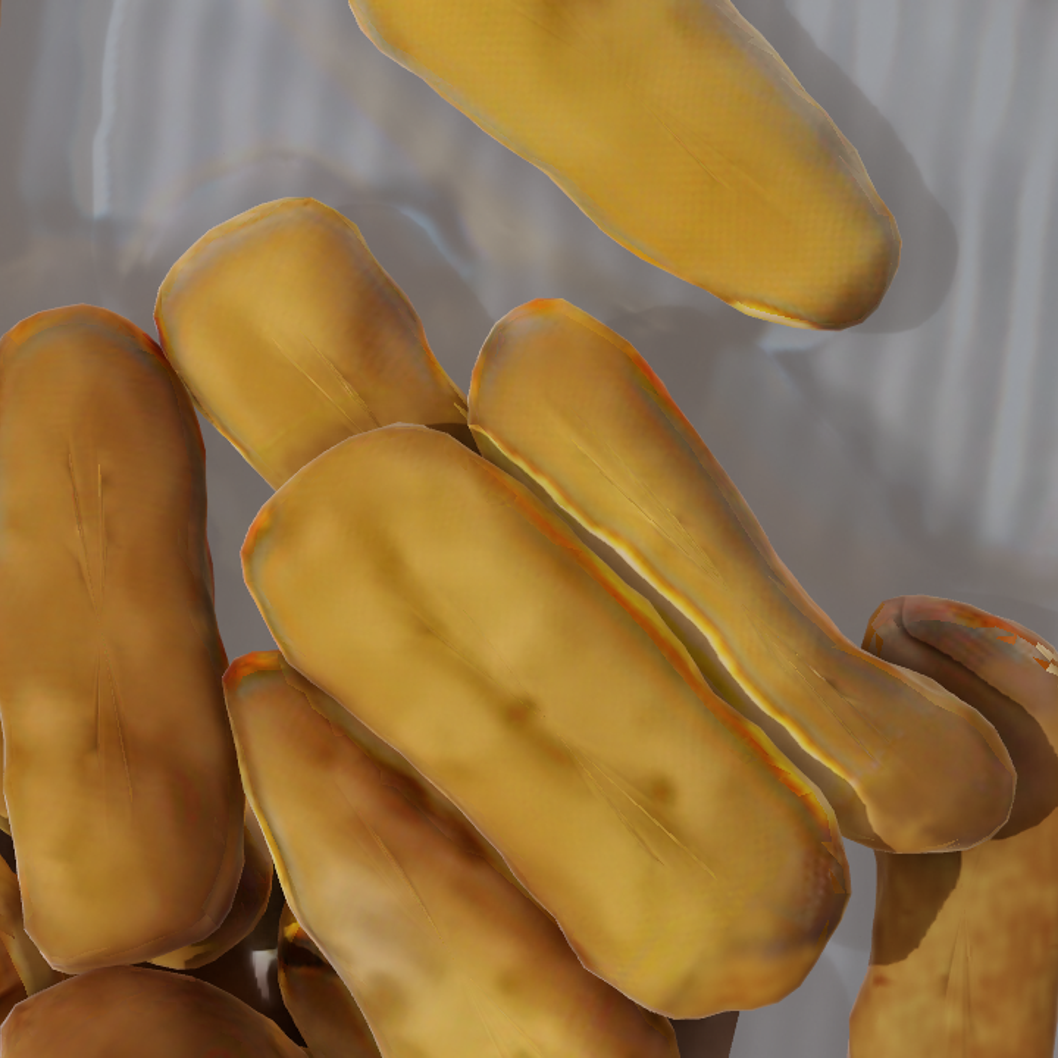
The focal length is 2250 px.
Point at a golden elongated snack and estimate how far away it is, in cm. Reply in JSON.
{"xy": [457, 632], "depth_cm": 37.3}
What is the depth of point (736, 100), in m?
0.40
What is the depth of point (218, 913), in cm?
38.1
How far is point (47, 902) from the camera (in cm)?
37.0
